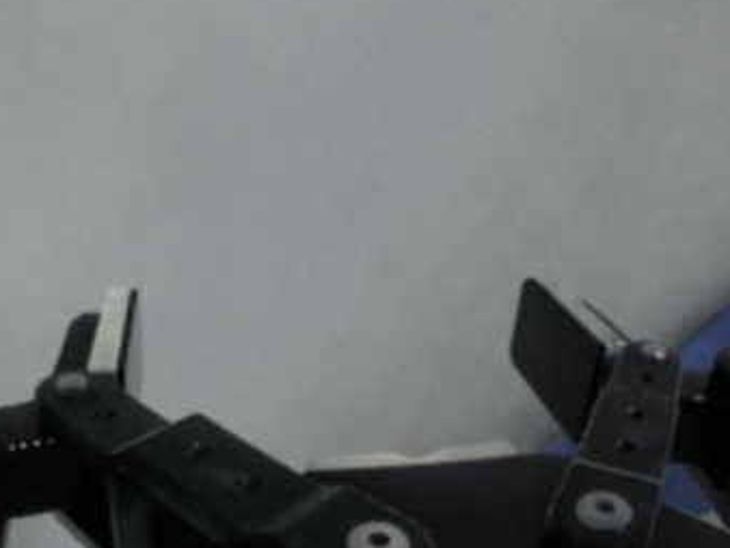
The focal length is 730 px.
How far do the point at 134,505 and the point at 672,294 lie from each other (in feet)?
0.891

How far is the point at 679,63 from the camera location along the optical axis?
0.264 metres

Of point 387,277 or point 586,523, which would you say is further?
point 387,277

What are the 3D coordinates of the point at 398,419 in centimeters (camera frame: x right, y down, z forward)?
(1.5, 6.0, 30.0)

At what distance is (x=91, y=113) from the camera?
0.738 feet

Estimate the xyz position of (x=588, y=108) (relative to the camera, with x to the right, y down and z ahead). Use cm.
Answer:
(8.5, -5.9, 26.3)

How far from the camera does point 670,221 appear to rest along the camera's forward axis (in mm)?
291

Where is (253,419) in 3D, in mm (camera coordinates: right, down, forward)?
(-42, 58, 286)

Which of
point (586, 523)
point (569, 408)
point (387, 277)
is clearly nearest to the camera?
point (586, 523)

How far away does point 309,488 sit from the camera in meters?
0.081

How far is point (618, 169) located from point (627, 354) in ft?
0.548

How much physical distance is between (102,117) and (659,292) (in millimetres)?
237

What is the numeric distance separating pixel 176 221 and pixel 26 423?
15.2 cm

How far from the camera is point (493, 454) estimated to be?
4.03 inches

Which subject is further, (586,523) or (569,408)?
(569,408)

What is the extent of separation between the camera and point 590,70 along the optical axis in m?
0.257

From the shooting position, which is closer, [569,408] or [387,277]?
[569,408]

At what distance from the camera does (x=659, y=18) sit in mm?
255

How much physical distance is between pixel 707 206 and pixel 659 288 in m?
0.040

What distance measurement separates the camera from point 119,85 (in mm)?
223

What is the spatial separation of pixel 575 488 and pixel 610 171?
8.52 inches

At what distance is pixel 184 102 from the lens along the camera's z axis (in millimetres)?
230

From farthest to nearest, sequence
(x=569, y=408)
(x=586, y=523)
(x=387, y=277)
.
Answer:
(x=387, y=277) → (x=569, y=408) → (x=586, y=523)
